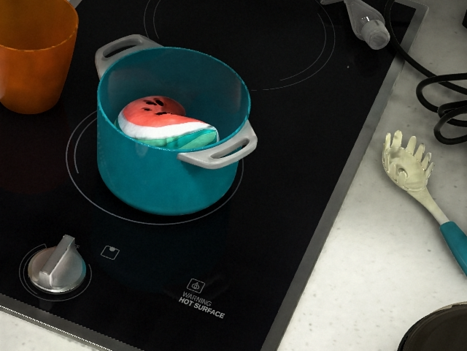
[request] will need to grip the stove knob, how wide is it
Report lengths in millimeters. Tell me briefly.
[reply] Somewhere near 41 mm.
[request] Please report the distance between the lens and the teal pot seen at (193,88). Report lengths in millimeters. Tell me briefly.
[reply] Roughly 899 mm from the viewpoint.
